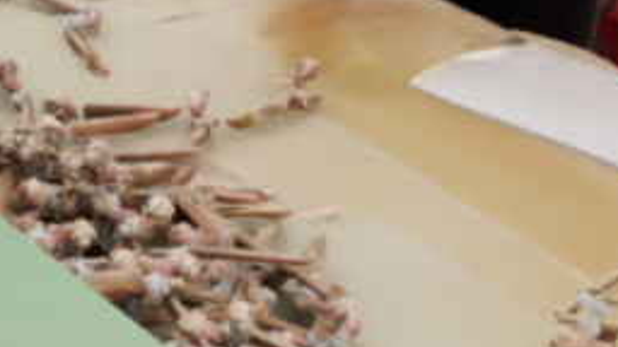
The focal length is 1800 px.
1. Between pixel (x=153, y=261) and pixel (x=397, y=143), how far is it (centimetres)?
around 20.2 cm
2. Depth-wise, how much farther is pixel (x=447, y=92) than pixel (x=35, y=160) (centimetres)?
around 16.5 cm
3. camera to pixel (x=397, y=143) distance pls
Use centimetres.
around 80.3 cm
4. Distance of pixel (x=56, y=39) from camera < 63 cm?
no
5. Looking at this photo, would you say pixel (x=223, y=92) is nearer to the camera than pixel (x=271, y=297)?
no
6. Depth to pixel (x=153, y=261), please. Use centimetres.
around 62.9 cm
